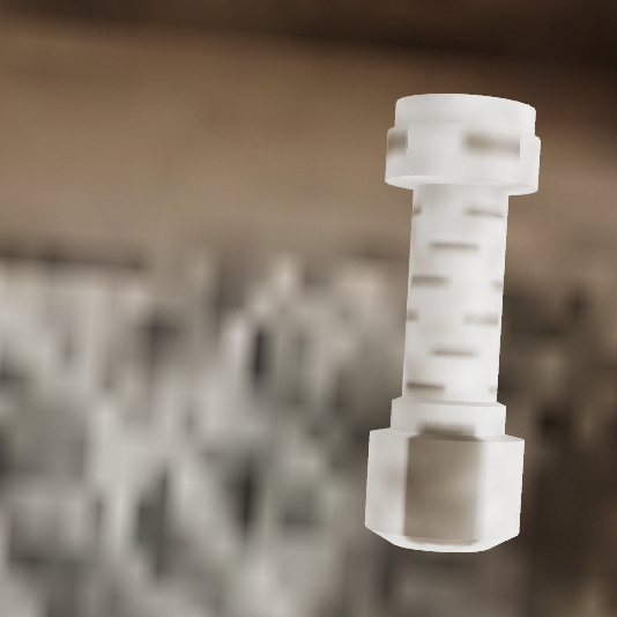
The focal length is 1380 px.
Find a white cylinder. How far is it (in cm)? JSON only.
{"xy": [448, 435], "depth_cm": 16.3}
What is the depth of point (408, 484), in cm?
16.2
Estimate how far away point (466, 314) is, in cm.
16.4
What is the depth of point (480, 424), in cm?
16.4
